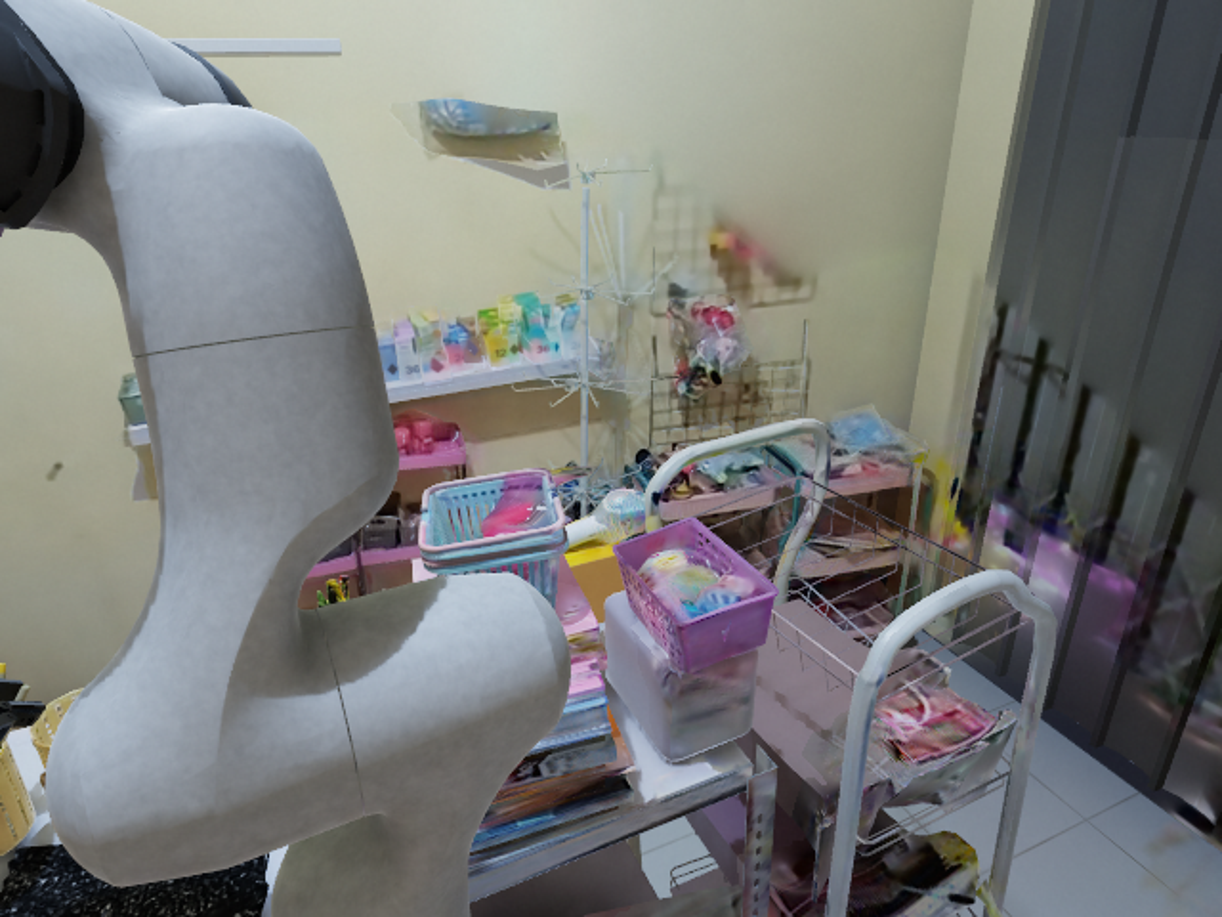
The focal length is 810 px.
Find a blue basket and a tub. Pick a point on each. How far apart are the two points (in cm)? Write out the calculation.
Blue basket: at (508, 551), depth ≈ 70.6 cm
Tub: at (720, 690), depth ≈ 83.4 cm
Offset across the image ≈ 25.5 cm
Depth offset = 83.4 - 70.6 = 12.8 cm
Total distance = √(offset across the image² + depth offset²) = √(25.5² + 12.8²) = 28.5 cm
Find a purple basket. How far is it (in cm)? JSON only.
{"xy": [753, 631], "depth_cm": 79.8}
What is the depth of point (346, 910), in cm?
43.3
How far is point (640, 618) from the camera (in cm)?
86.4
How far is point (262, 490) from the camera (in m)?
0.355
